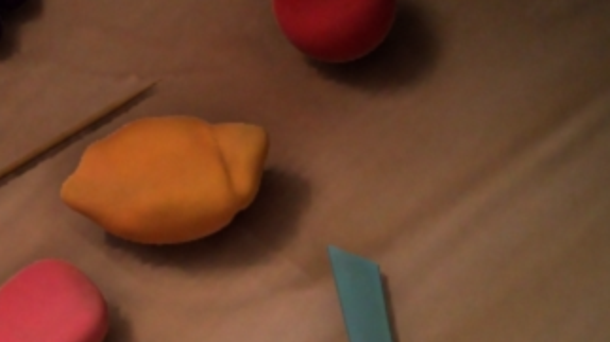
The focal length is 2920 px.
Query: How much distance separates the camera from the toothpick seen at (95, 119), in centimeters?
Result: It's roughly 69.3 cm from the lens.
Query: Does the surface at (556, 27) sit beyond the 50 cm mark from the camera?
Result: Yes.
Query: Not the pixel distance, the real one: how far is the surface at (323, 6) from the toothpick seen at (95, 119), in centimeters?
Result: It's about 6.1 cm.
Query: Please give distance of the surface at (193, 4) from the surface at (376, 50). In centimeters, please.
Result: Close to 4.6 cm.
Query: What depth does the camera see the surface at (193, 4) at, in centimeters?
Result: Its depth is about 71.1 cm.
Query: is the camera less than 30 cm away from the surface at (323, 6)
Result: No.
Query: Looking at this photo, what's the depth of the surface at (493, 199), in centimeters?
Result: Its depth is about 69.0 cm.
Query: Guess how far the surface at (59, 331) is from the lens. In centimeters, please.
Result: Roughly 65.2 cm from the viewpoint.
